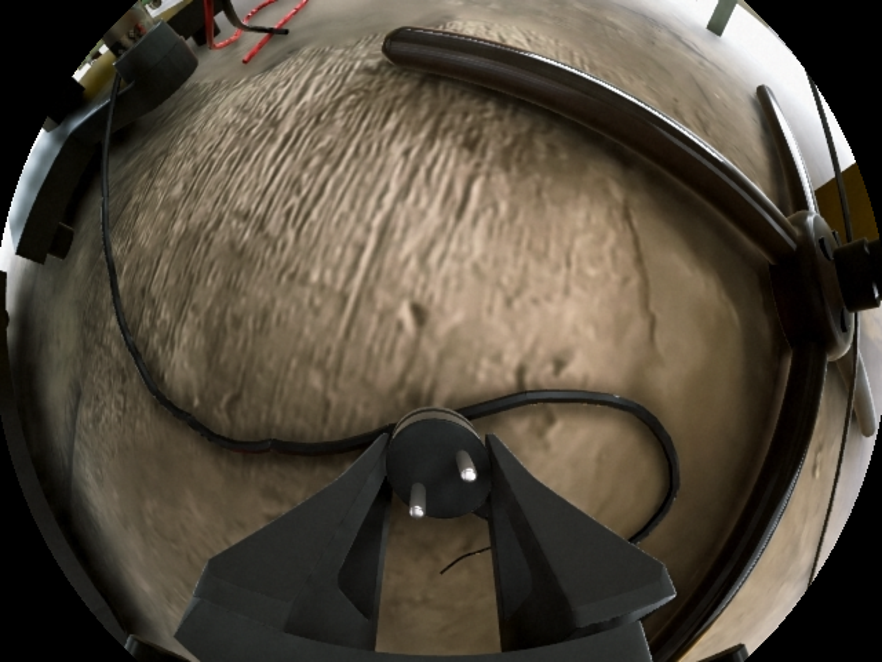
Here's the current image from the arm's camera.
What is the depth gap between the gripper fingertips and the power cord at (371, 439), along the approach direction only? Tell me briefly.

Estimated 0.3 inches.

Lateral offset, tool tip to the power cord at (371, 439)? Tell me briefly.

Around 1.0 inches to the left.

